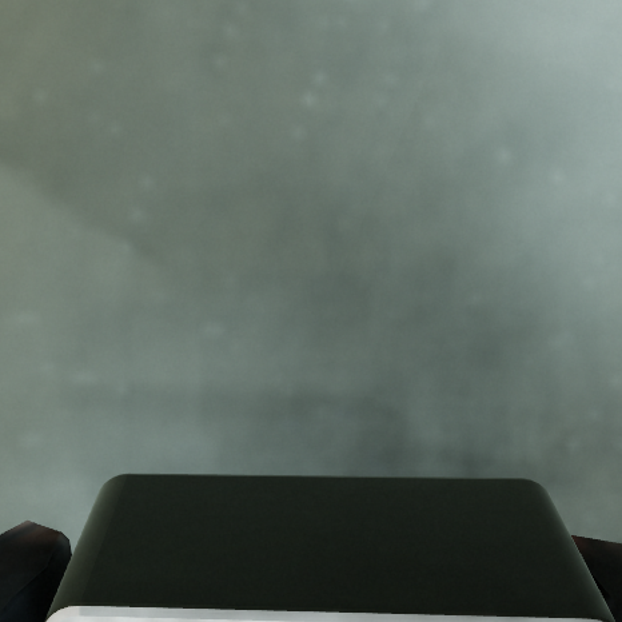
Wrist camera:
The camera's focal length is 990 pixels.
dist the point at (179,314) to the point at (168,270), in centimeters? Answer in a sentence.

A straight line from the point at (179,314) to the point at (168,270) would be 0.5 cm long.

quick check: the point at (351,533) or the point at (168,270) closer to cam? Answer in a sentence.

Comparing the point at (351,533) and the point at (168,270), the smaller distance from the camera belongs to the point at (351,533).

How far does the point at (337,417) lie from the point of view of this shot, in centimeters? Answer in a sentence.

The photo places the point at (337,417) at a depth of 12.1 cm.

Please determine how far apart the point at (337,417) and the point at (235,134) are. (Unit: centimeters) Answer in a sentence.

Going straight from the point at (337,417) to the point at (235,134) covers 3.6 cm.

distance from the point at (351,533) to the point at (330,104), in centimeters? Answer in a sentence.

The actual distance between the point at (351,533) and the point at (330,104) is close to 5.6 cm.

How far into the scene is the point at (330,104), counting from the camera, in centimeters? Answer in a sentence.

The camera sees the point at (330,104) at a depth of 11.1 cm.

